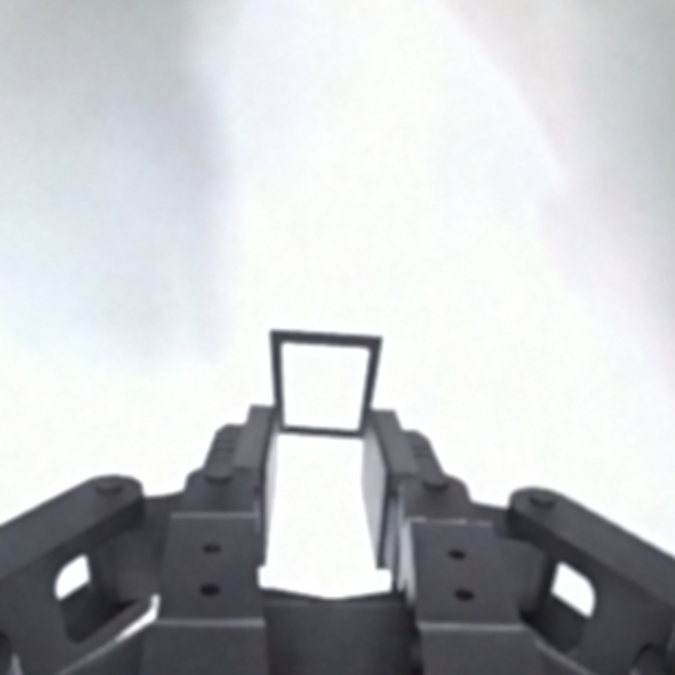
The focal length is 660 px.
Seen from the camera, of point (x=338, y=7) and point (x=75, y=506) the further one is point (x=338, y=7).
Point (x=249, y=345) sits 26 cm from the camera.
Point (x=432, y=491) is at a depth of 11 cm.
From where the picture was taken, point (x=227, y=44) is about 26 cm away.
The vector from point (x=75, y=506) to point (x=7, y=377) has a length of 18 cm.
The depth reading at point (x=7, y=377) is 25 cm.
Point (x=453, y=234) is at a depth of 26 cm.
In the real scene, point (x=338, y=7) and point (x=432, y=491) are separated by 22 cm, point to point.
